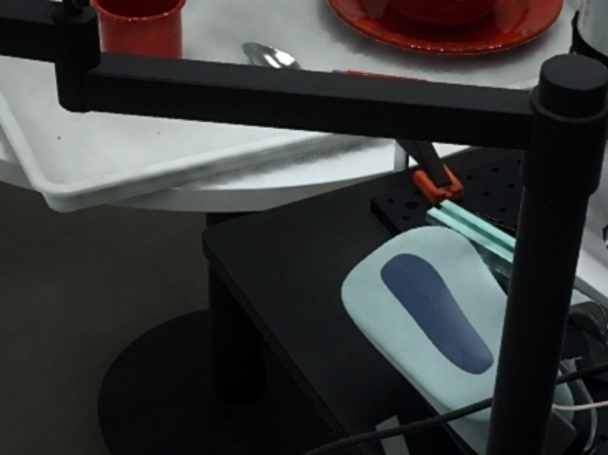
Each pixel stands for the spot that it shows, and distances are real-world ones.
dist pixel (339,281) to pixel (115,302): 1.24 m
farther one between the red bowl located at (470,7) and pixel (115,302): pixel (115,302)
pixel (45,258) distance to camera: 2.49 m
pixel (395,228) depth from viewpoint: 1.25 m
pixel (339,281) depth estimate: 1.21 m
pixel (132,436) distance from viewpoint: 2.16 m
